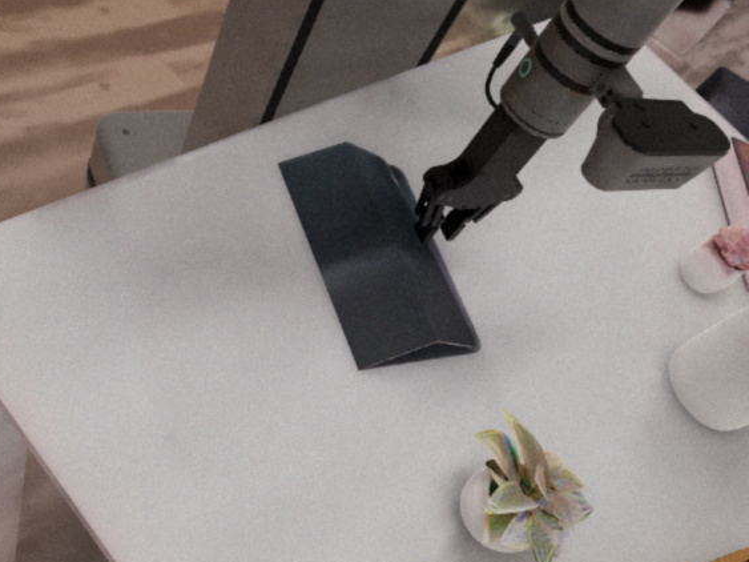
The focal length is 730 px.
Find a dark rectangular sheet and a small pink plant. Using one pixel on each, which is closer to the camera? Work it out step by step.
Dark rectangular sheet: at (353, 228), depth ≈ 62.5 cm
Small pink plant: at (724, 249), depth ≈ 75.8 cm
Depths: 62.5 < 75.8
Answer: dark rectangular sheet
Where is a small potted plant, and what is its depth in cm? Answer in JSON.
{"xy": [548, 509], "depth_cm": 48.9}
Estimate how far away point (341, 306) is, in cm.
59.3
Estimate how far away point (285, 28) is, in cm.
82.5
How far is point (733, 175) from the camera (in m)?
0.92
